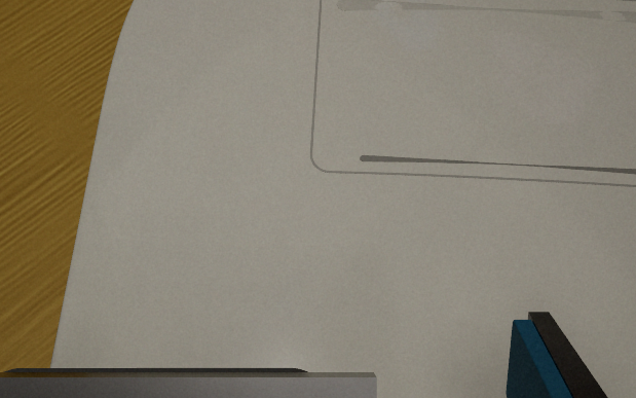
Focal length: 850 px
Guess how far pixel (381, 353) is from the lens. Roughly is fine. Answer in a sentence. Pixel (381, 353) appears at a camera distance of 8 in.
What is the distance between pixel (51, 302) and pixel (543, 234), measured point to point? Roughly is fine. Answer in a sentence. The distance separating pixel (51, 302) and pixel (543, 234) is roughly 11 in.
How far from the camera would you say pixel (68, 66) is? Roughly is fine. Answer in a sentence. The scene depth at pixel (68, 66) is 19 in.
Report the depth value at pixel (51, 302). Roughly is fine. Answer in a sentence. Seen from the camera, pixel (51, 302) lies at a depth of 17 in.
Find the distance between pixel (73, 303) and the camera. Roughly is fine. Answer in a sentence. The picture puts pixel (73, 303) at a depth of 9 in.
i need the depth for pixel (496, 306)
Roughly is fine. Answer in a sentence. In this image, the depth of pixel (496, 306) is roughly 9 in.
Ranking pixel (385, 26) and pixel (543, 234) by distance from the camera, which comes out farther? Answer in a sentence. Comparing pixel (543, 234) and pixel (385, 26), the more distant object is pixel (385, 26).
